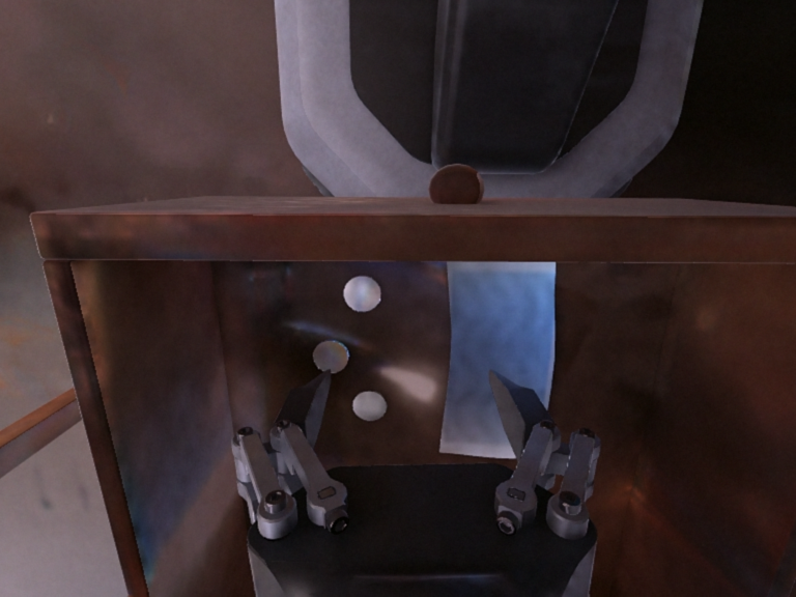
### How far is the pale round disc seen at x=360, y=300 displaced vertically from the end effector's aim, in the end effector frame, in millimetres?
23 up

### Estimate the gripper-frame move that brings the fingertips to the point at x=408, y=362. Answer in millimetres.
1 right / 24 down / 57 forward

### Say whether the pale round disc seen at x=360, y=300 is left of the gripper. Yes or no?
yes

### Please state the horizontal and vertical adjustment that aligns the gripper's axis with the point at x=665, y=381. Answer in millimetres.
179 right / 34 down

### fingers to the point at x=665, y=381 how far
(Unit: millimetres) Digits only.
188

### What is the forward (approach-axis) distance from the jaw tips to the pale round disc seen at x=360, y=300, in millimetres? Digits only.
54

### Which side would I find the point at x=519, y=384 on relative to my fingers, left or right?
right

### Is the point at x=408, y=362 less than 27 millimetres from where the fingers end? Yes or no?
no

